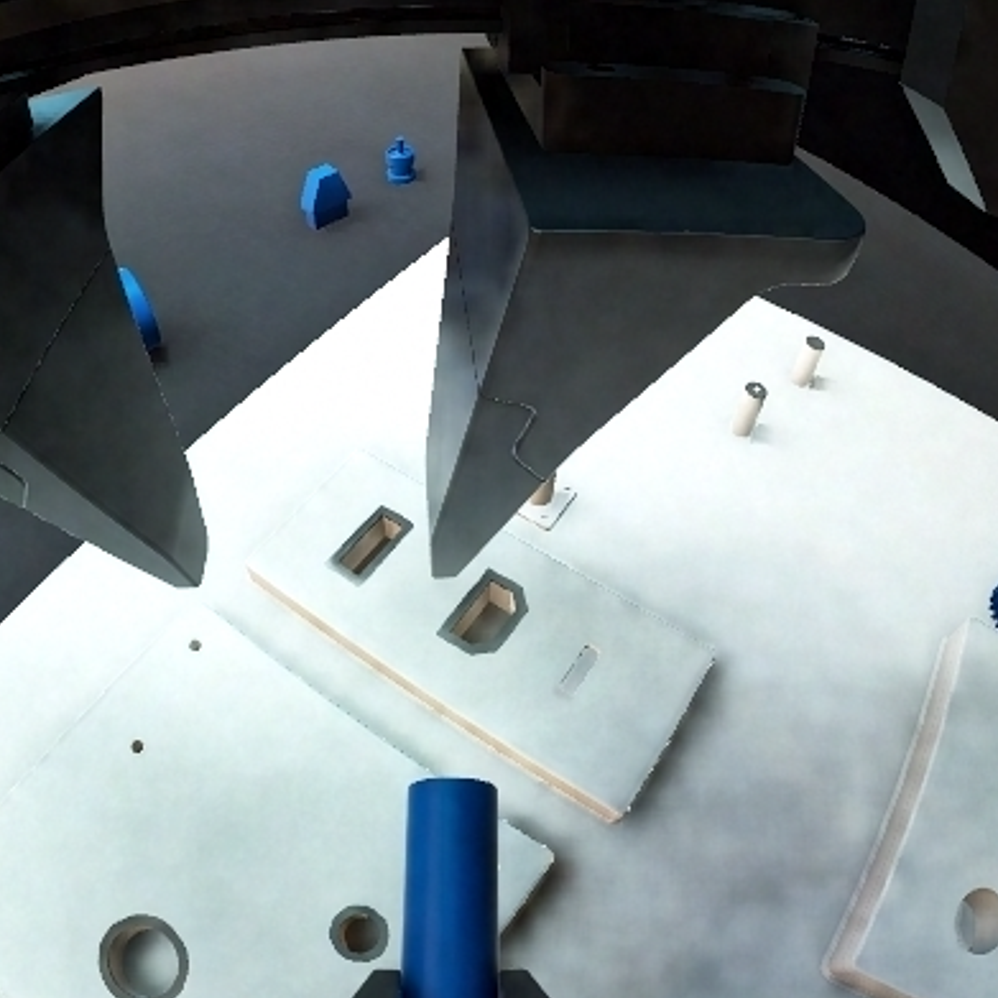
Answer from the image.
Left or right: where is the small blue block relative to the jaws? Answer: left
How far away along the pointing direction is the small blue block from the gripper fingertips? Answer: about 23.0 centimeters
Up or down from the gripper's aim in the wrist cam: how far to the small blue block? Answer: up 18.1 centimeters
